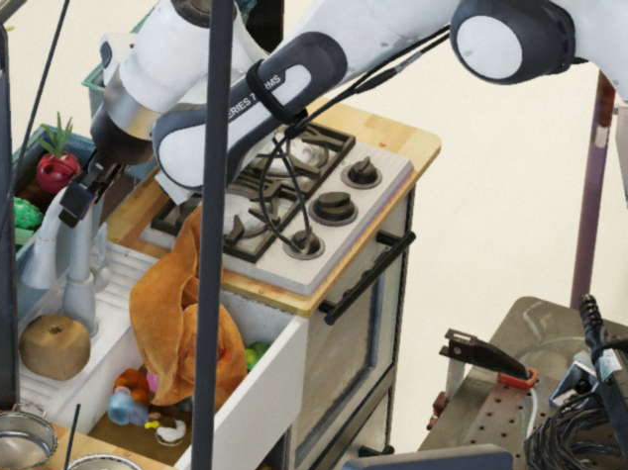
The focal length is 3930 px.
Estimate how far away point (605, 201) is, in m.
5.681
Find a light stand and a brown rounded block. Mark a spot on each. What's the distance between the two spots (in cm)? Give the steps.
Light stand: at (220, 106), depth ~ 318.8 cm
Brown rounded block: at (56, 340), depth ~ 438.2 cm
Difference in the image plane ~ 23.4 cm
Depth difference = 438.2 - 318.8 = 119.4 cm
Straight-line distance = sqrt(difference in the image plane**2 + depth difference**2) = sqrt(23.4**2 + 119.4**2) = 121.7 cm
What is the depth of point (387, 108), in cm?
584.1
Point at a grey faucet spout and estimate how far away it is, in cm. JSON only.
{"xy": [46, 269], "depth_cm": 432.6}
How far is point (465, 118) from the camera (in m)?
5.828
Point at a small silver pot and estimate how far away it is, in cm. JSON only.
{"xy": [12, 442], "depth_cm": 433.2}
